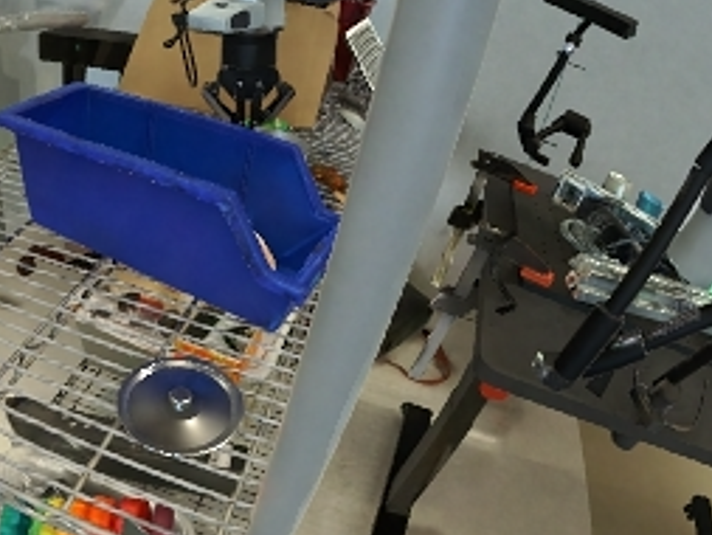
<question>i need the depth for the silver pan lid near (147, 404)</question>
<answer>37.6 cm</answer>
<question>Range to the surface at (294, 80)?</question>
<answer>89.5 cm</answer>
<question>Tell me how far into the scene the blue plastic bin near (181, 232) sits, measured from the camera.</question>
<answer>44.8 cm</answer>
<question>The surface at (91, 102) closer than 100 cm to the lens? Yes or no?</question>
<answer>yes</answer>
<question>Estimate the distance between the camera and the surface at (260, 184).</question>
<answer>53.5 cm</answer>
